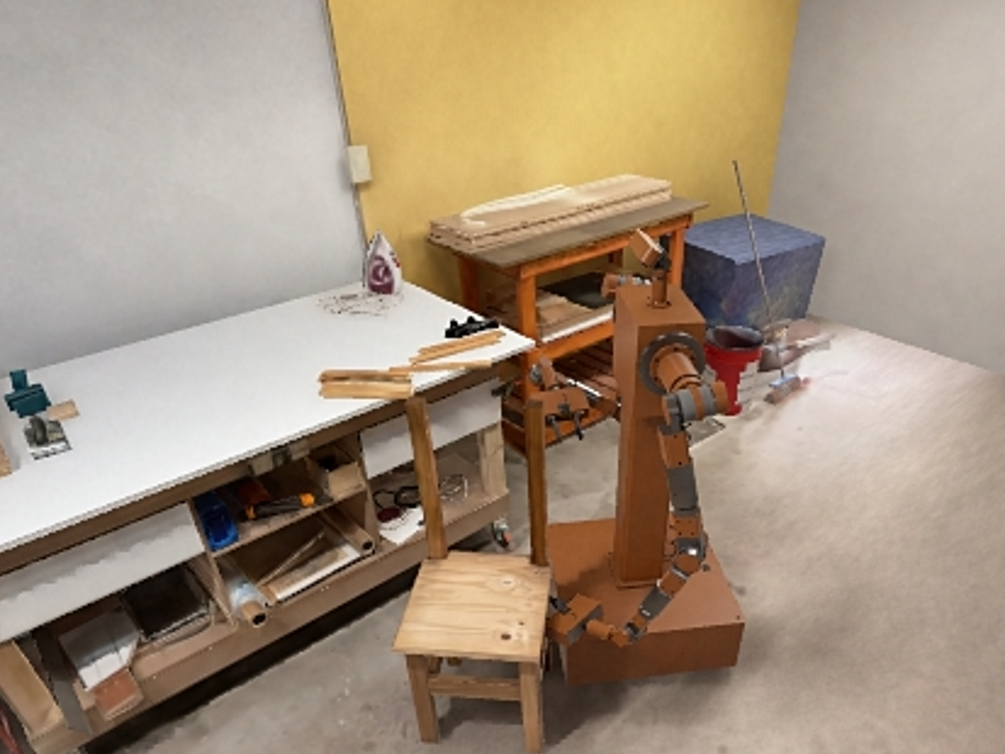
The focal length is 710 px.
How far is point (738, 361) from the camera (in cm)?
350.3
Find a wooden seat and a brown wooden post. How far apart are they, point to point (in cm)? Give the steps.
Wooden seat: pixel (451, 606), depth ≈ 192.3 cm
Brown wooden post: pixel (541, 536), depth ≈ 199.6 cm
Offset across the image ≈ 30.6 cm
Depth offset = 199.6 - 192.3 = 7.3 cm
Total distance = sqrt(offset across the image^2 + depth offset^2) = sqrt(30.6^2 + 7.3^2) = 31.5 cm
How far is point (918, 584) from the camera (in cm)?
264.5
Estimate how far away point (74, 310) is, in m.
2.325
